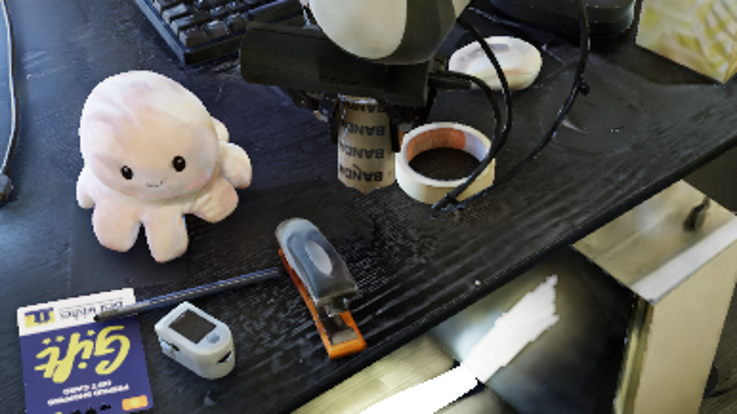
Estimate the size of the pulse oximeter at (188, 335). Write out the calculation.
True size: about 6.6 cm
Edge pixels: (162, 320), (234, 363)
Size in the image = sqrt((234 - 162)^2 + (363 - 320)^2) = 84 px
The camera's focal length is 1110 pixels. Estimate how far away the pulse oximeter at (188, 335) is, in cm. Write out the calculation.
Distance from the camera = focal length * true size / size in the image = 1110 * 6.6 / 84 = 87.2 cm
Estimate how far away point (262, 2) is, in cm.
118.7
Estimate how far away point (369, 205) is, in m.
1.035
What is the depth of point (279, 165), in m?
1.062
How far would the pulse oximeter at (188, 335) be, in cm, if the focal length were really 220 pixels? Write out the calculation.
Distance from the camera = focal length * true size / size in the image = 220 * 6.6 / 84 = 17.3 cm
